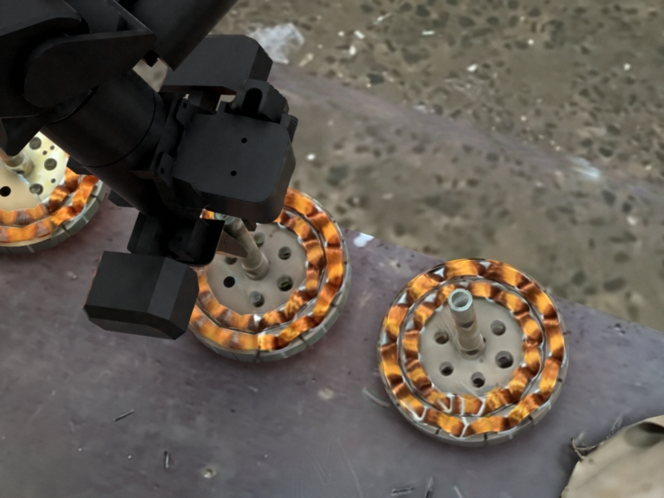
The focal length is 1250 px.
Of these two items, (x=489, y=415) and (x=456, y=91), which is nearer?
(x=489, y=415)

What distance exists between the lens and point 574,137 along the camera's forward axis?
222.4 centimetres

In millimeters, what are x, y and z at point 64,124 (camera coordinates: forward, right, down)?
(628, -134, -62)

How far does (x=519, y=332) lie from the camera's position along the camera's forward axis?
2.679 ft

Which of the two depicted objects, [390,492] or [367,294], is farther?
[367,294]

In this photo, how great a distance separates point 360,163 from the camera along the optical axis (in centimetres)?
218.0

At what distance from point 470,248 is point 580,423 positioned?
4.110 ft

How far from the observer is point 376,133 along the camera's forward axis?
2.222 m

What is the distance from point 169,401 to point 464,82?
1562mm

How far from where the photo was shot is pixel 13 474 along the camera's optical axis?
80.0 cm

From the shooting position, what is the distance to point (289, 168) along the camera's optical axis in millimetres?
691

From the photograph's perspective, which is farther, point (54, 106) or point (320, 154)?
point (320, 154)

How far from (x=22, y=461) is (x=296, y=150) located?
1.429 m

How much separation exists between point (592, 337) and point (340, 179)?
1311 millimetres

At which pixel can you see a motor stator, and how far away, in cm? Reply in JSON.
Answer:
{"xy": [412, 331], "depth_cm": 82.4}

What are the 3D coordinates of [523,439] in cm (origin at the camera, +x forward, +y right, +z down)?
(82.2, 12.6, 12.5)

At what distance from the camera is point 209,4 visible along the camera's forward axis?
63.9 cm

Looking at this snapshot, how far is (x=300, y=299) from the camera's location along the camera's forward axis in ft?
2.729
